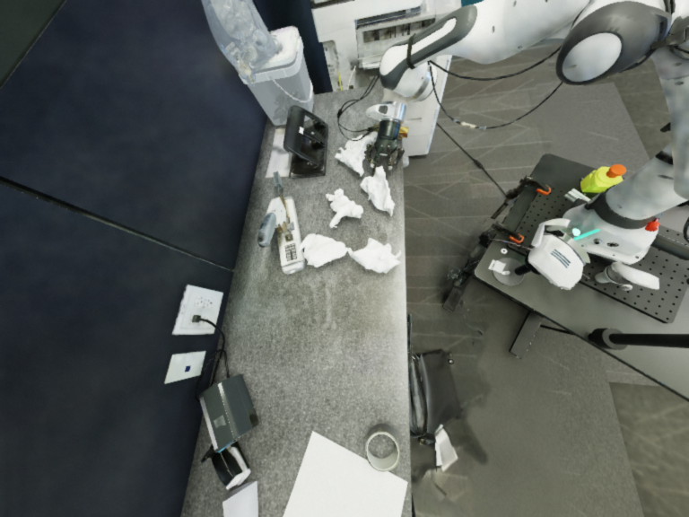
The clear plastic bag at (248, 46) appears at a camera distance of 28.4 inches.
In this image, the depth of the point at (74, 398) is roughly 16.0 inches.
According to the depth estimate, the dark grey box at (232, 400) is 24.1 inches from the camera.
